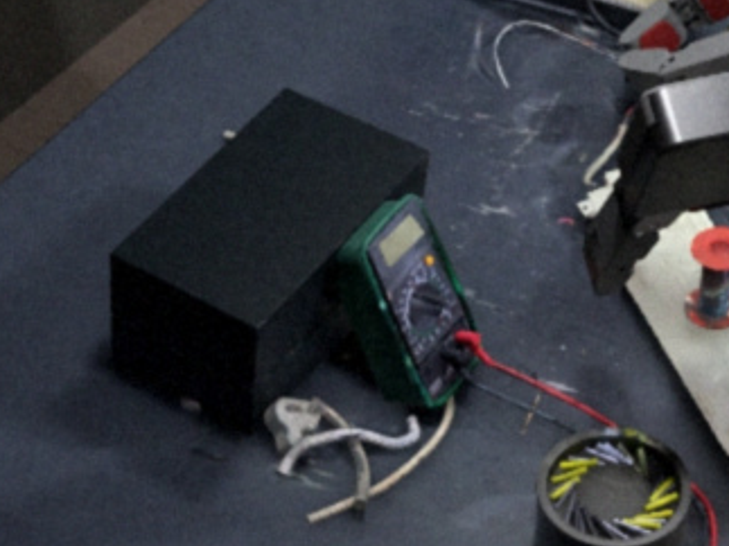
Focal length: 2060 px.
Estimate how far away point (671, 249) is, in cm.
163.0
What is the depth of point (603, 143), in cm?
174.4
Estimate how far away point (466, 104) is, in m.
1.79
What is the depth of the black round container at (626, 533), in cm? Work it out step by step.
Actual span: about 10.1 cm
Edges: (537, 513), (688, 519)
Span in pixels = sqrt((688 - 537)^2 + (519 - 513)^2) = 151 px
Depth = focal length * actual span / span in pixels = 2060 * 10.1 / 151 = 137.8 cm
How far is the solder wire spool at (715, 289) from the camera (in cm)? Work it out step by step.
Actual span: about 8.0 cm
Edges: (711, 329), (723, 227)
Span in pixels = sqrt((723 - 711)^2 + (329 - 227)^2) = 103 px
Depth = focal length * actual span / span in pixels = 2060 * 8.0 / 103 = 160.0 cm
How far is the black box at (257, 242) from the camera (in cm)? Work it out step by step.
Actual span: about 25.6 cm
Edges: (172, 397), (332, 108)
Span in pixels = sqrt((332 - 172)^2 + (397 - 108)^2) = 330 px
Depth = focal length * actual span / span in pixels = 2060 * 25.6 / 330 = 159.8 cm
